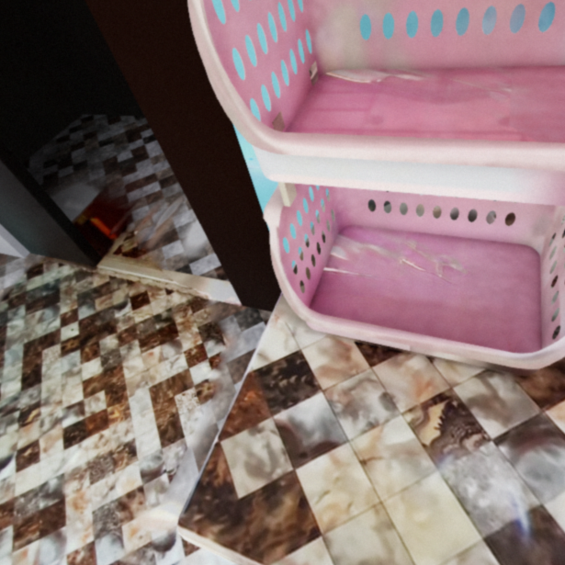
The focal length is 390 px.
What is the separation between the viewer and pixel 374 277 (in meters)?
0.561

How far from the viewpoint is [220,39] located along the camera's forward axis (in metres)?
0.281

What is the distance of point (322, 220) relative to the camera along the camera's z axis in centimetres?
56.1

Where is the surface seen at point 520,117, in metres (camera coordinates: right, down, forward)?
(0.206, -0.143, 0.321)

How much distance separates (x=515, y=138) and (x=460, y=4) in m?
0.156

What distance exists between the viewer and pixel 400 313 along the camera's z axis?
516 mm

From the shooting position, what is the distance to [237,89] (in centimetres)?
30.6

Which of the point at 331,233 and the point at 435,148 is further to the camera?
the point at 331,233

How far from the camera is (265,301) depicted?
1242mm

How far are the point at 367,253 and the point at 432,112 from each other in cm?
26.6

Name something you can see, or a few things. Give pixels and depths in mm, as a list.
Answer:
- pink basket (460, 266): 540 mm

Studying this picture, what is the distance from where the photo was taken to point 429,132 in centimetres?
33.4

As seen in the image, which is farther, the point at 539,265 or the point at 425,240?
the point at 425,240

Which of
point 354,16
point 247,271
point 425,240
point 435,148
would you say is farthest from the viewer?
point 247,271

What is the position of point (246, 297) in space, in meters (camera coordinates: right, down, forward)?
(-0.111, 0.044, 1.265)

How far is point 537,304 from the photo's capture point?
0.480 m

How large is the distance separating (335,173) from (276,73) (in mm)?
128

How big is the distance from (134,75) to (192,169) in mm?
210
